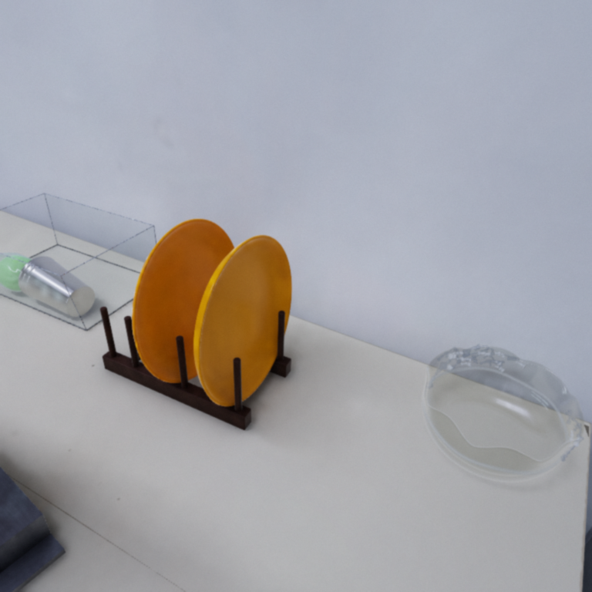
Depth of the dark brown wooden plate rack at column 237, row 418 minus depth of the spot at column 83, row 564 in centimetres?
12.5 cm
Give the 3D distance separating the dark brown wooden plate rack at column 237, row 418 and the clear glass bowl at column 495, row 430. Report lengths in centimetres.
29.9 cm
How far do you reckon the spot at column 455, row 163 is from the spot at column 83, row 564 in centimetres?
53.5 cm
Which is more close to camera, the spot at column 102, row 77 or the spot at column 553, row 306?
The spot at column 553, row 306
